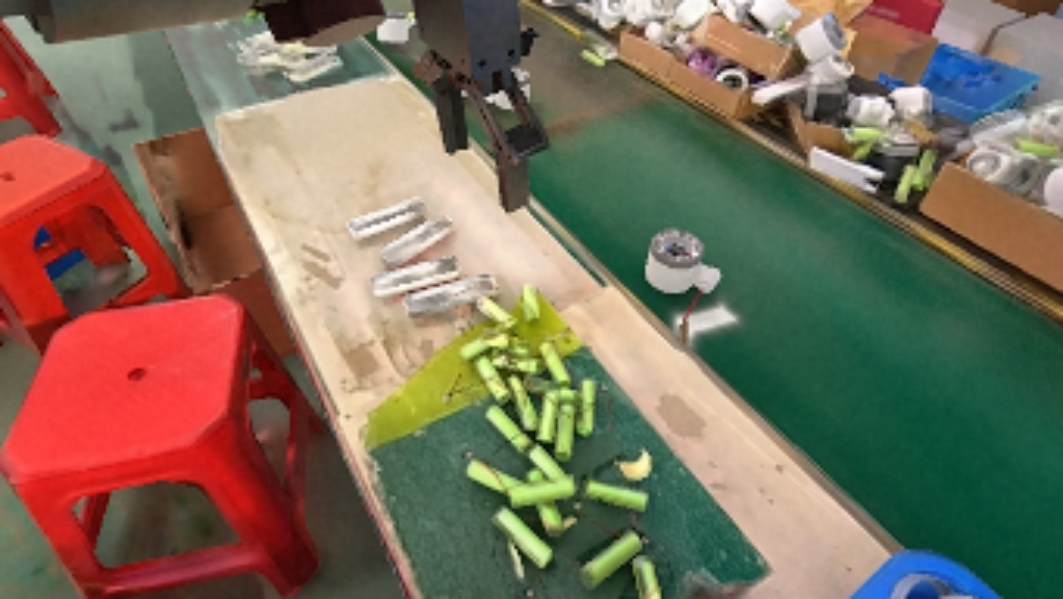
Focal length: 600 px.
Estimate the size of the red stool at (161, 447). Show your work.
Physical size ≈ 50.0 cm
Endpoints: (78, 317), (242, 573)
Apparent size = √((242 − 78)² + (573 − 317)²) = 304 px
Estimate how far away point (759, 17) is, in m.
0.969
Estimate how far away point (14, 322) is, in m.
1.312
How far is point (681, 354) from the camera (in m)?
0.620
